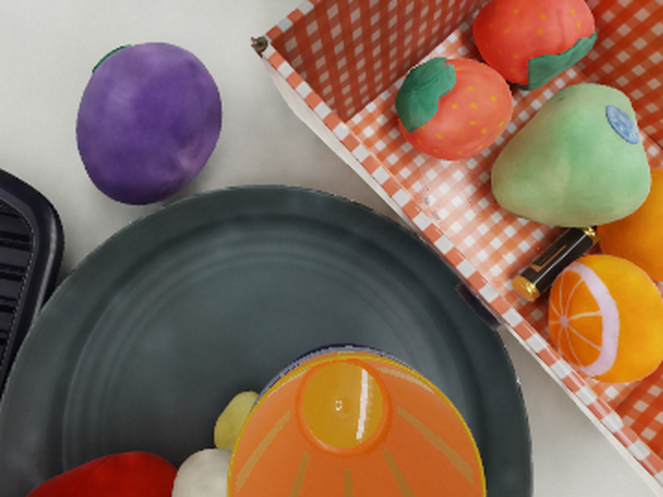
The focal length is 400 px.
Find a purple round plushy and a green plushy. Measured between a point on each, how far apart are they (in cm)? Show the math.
Purple round plushy: pixel (174, 106), depth ≈ 19.0 cm
Green plushy: pixel (586, 163), depth ≈ 17.2 cm
Gap in the image plane ≈ 18.4 cm
Depth gap = 19.0 - 17.2 = 1.8 cm
Total distance = √(gap in the image plane² + depth gap²) = √(18.4² + 1.8²) = 18.5 cm
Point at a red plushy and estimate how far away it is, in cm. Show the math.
Location: (460, 93)
Opposite edges: (397, 109), (513, 109)
Size in the image = 513 - 397 = 116 px
True size ≈ 5.5 cm
Depth = focal length × true size / size in the image = 400 × 5.5 / 116 = 19.0 cm
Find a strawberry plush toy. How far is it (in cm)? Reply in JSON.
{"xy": [536, 32], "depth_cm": 19.6}
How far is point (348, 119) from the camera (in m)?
0.232
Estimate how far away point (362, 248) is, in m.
0.227
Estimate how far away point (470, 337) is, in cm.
20.5
